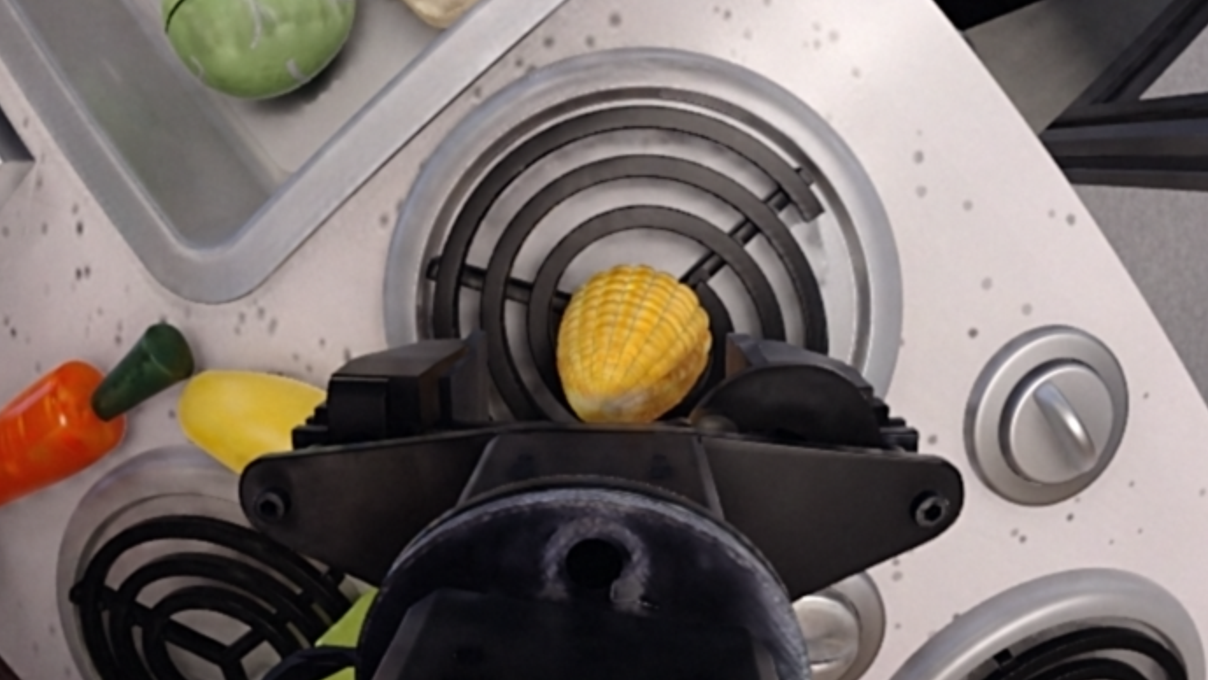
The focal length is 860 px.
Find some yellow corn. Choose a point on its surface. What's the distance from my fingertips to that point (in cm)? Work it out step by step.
Where the fingertips would meet: at (606, 391), depth ~ 17.6 cm
Yellow corn: at (612, 361), depth ~ 17.5 cm
Forward = object depth - fingertip depth = 17.5 - 17.6 = -0.1 cm
Right of the fingertips ~ 0.1 cm
Down from the fingertips ~ -0.6 cm
Total distance = sqrt(forward**2 + right**2 + down**2) = sqrt((-0.1)**2 + 0.1**2 + (-0.6)**2) = 0.6 cm
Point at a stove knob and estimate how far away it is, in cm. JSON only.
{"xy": [1042, 437], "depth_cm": 21.8}
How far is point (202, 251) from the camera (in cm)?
22.1
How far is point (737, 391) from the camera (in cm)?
11.9
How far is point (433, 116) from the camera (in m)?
0.218
